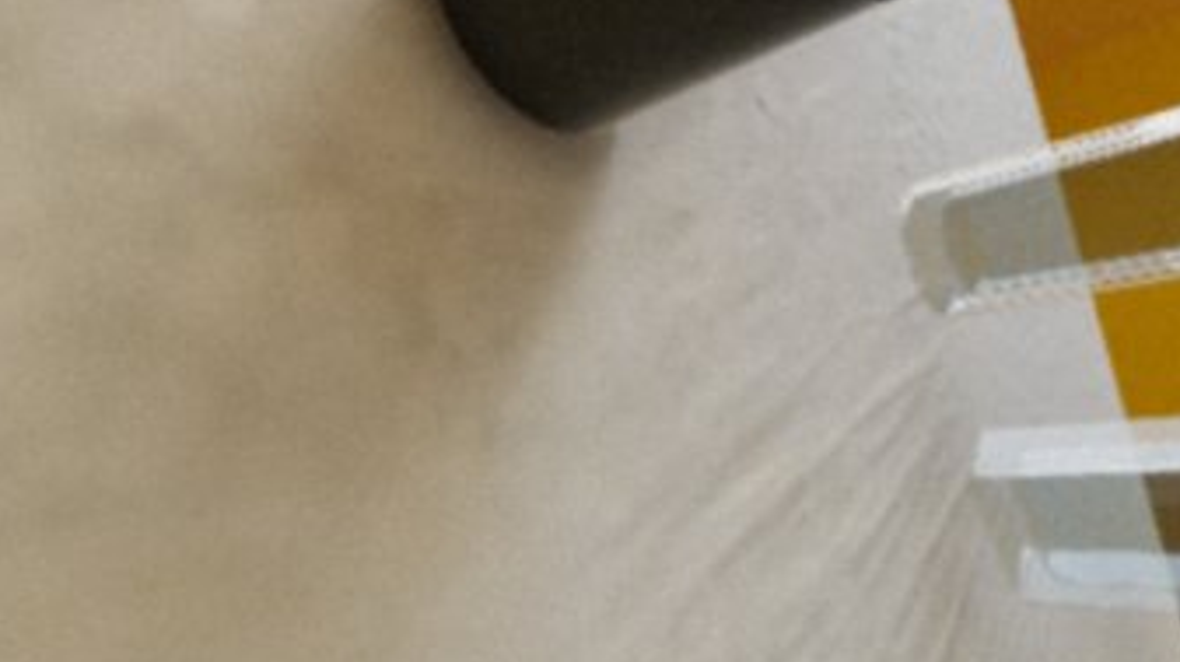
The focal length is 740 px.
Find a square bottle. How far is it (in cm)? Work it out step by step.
Position in the image: (1108, 544)
Endpoints: (1131, 420), (1144, 612)
Size in pixels = sqrt((1144 - 1131)^2 + (612 - 420)^2) = 192 px
Actual size ≈ 3.9 cm
Distance = focal length * actual size / size in pixels = 740 * 3.9 / 192 = 15.0 cm
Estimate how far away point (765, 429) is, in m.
0.10
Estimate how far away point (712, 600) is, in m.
0.09
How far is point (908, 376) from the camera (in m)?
0.15
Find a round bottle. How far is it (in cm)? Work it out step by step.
Position in the image: (1150, 229)
Endpoints: (1067, 140), (1098, 293)
Size in pixels = sqrt((1098 - 1067)^2 + (293 - 140)^2) = 156 px
Actual size ≈ 3.0 cm
Distance = focal length * actual size / size in pixels = 740 * 3.0 / 156 = 14.2 cm
